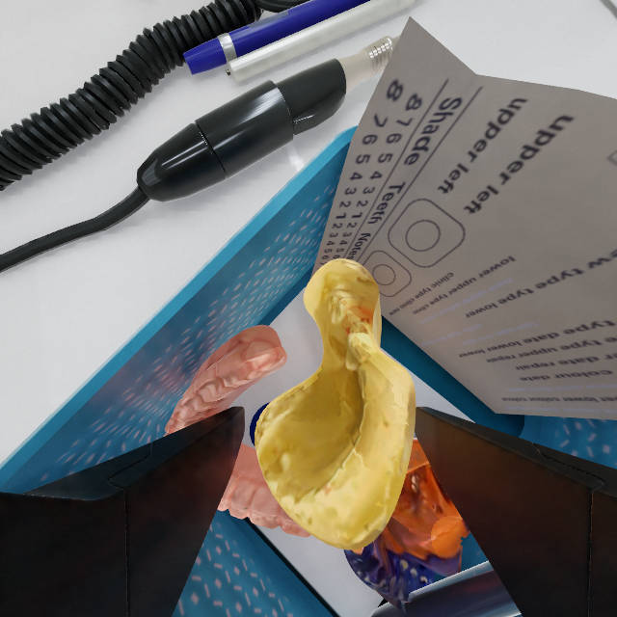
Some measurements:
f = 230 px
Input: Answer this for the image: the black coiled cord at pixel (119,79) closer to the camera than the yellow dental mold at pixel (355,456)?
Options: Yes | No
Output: No
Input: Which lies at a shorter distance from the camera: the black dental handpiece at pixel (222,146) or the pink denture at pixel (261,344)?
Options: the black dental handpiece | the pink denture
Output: the pink denture
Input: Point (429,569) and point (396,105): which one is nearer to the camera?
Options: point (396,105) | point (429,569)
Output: point (396,105)
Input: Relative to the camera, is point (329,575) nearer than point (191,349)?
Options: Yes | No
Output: No
